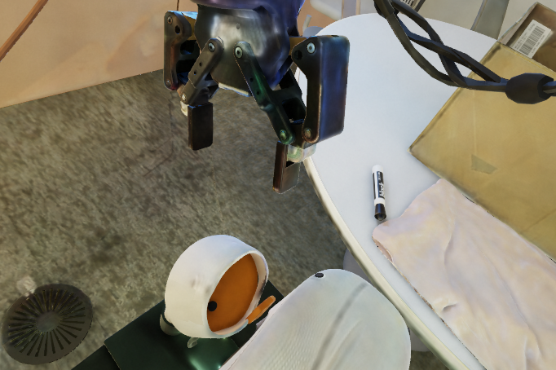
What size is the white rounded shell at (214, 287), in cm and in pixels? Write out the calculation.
Physical span ≈ 10.0 cm
Opposite edges: (168, 321), (262, 254)
Apparent span = sqrt((262 - 168)^2 + (321 - 254)^2) = 115 px
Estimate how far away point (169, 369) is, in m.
0.366
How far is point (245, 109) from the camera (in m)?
1.828
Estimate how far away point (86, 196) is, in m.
1.281
